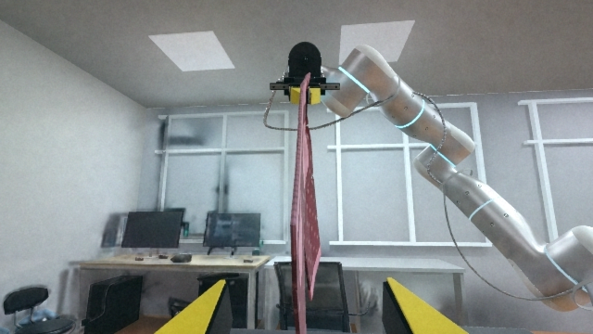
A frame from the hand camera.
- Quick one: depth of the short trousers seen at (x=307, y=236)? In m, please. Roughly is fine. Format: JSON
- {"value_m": 0.44}
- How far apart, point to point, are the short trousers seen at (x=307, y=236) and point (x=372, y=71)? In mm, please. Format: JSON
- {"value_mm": 438}
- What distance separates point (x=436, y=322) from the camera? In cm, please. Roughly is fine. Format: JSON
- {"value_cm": 9}
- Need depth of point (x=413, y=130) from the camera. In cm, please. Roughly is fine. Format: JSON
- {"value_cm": 78}
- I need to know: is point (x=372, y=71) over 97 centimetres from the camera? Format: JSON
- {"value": false}
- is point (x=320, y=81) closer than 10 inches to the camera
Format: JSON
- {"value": false}
